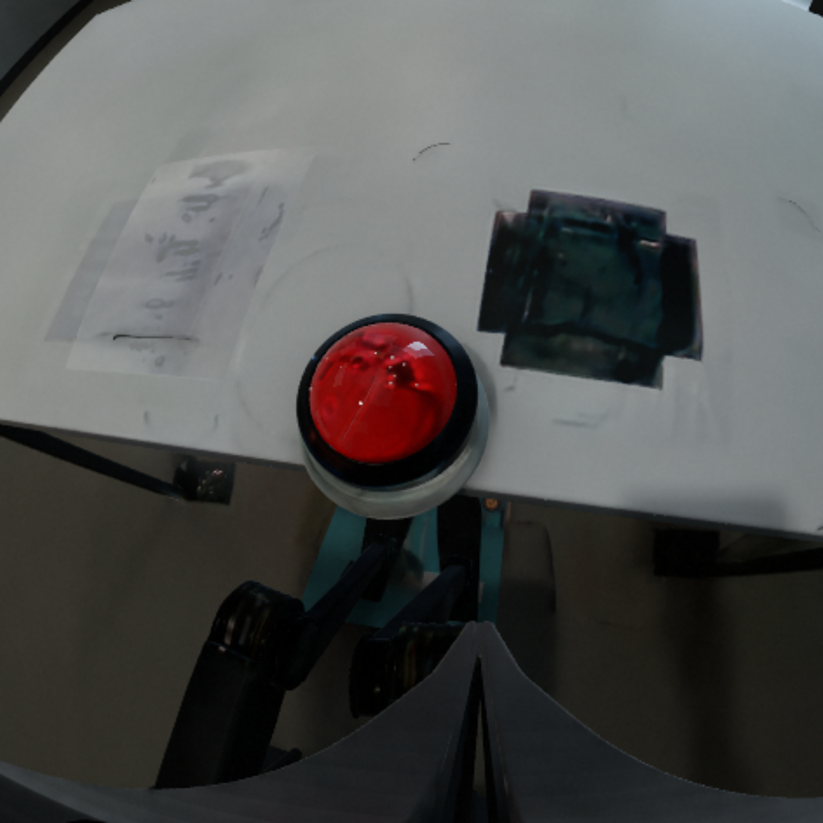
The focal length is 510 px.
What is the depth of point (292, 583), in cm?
101.0
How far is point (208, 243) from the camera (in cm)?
33.7
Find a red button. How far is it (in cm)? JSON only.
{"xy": [398, 396], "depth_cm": 24.2}
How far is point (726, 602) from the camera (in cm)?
99.7
